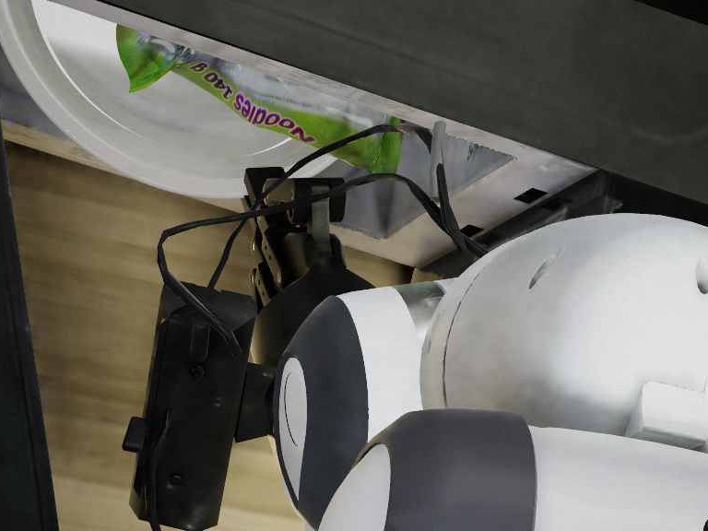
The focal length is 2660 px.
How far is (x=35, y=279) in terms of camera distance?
1.472 meters

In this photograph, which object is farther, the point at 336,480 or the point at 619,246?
the point at 336,480

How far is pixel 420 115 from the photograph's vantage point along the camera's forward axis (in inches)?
51.77

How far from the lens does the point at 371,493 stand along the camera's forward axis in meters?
0.763

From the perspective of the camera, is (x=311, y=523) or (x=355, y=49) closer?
(x=311, y=523)

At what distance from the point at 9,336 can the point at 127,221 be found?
31.8 centimetres

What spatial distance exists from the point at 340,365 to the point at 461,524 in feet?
1.319

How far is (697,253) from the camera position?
837 millimetres

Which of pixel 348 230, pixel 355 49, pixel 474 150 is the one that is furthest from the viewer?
pixel 348 230

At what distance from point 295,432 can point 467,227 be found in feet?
1.084

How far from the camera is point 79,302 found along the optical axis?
1479mm

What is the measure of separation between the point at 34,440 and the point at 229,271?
0.349m

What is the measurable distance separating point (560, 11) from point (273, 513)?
34.4 centimetres

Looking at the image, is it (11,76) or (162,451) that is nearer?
(162,451)

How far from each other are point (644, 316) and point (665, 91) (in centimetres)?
53.9

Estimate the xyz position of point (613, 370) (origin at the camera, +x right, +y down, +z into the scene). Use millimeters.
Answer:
(80, 32, 825)

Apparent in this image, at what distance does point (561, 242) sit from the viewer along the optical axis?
0.876 meters

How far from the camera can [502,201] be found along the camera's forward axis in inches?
55.45

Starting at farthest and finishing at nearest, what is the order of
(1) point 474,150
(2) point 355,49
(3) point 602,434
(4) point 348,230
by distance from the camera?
(4) point 348,230
(1) point 474,150
(2) point 355,49
(3) point 602,434

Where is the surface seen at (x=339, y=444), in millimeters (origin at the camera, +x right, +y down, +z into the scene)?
(-6, 77, 1143)

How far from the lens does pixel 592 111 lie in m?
1.331

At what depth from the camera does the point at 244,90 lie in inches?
56.24

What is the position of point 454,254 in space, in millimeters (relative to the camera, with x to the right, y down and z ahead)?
(57, -6, 1493)
